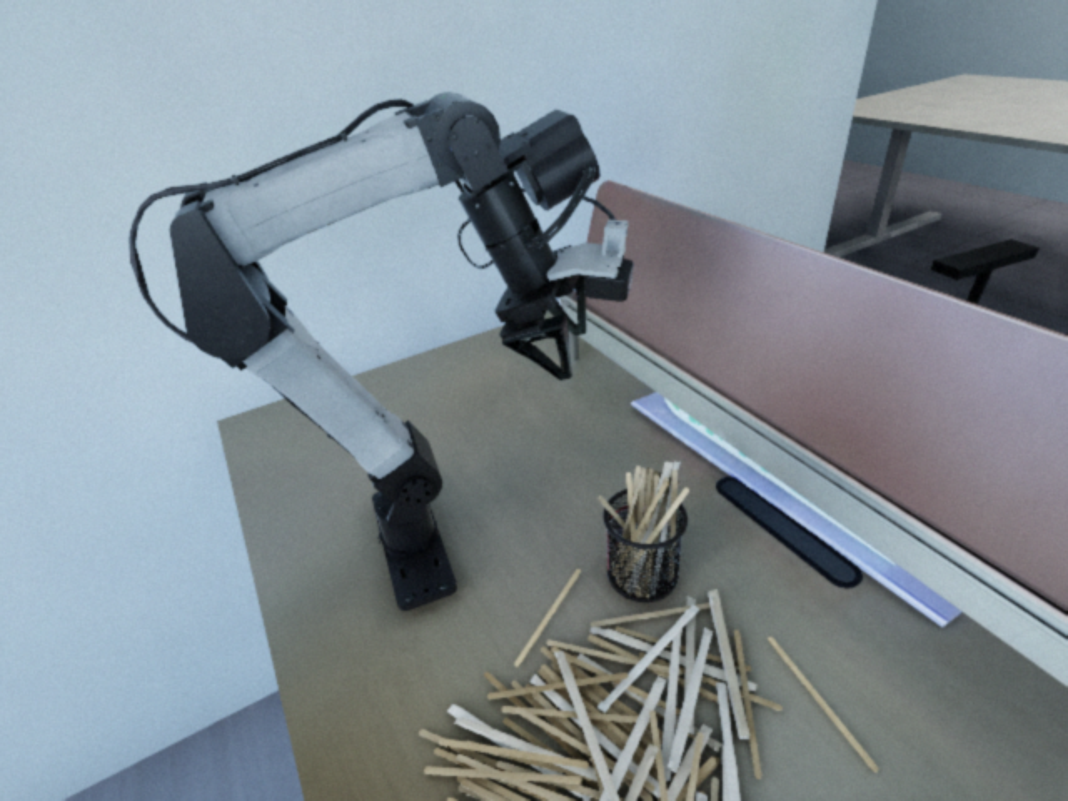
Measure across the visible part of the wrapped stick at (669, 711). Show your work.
Physical span: about 13.8 cm
Endpoints: (664, 777), (677, 634)
Apparent span = sqrt((677 - 664)^2 + (777 - 634)^2) = 144 px
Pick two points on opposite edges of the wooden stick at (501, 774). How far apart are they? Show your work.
Physical span: about 14.1 cm
Endpoints: (423, 770), (582, 780)
Apparent span = sqrt((582 - 423)^2 + (780 - 770)^2) = 159 px
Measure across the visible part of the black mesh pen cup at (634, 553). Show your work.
Physical span: about 8.0 cm
Endpoints: (607, 555), (680, 552)
Apparent span = sqrt((680 - 607)^2 + (555 - 552)^2) = 73 px
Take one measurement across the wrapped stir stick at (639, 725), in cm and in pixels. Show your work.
Physical span: about 10.9 cm
Endpoints: (614, 783), (661, 677)
Apparent span = sqrt((661 - 614)^2 + (783 - 677)^2) = 116 px
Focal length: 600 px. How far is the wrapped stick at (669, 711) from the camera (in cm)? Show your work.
Distance = focal length * physical span / apparent span = 600 * 13.8 / 144 = 57.5 cm
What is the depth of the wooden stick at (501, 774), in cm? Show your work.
Distance = focal length * physical span / apparent span = 600 * 14.1 / 159 = 53.2 cm
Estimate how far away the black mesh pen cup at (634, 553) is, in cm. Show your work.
Distance = focal length * physical span / apparent span = 600 * 8.0 / 73 = 65.8 cm
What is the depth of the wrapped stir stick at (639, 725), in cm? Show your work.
Distance = focal length * physical span / apparent span = 600 * 10.9 / 116 = 56.4 cm
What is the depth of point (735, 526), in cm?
74.9
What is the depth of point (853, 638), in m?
0.616
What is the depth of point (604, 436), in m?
0.915
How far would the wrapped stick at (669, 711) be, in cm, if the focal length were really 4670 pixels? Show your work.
Distance = focal length * physical span / apparent span = 4670 * 13.8 / 144 = 447.5 cm
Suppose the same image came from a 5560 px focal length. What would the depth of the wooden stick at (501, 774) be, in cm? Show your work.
Distance = focal length * physical span / apparent span = 5560 * 14.1 / 159 = 493.1 cm
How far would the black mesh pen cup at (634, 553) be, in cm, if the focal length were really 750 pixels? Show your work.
Distance = focal length * physical span / apparent span = 750 * 8.0 / 73 = 82.2 cm
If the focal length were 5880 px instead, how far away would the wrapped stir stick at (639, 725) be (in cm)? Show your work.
Distance = focal length * physical span / apparent span = 5880 * 10.9 / 116 = 552.5 cm
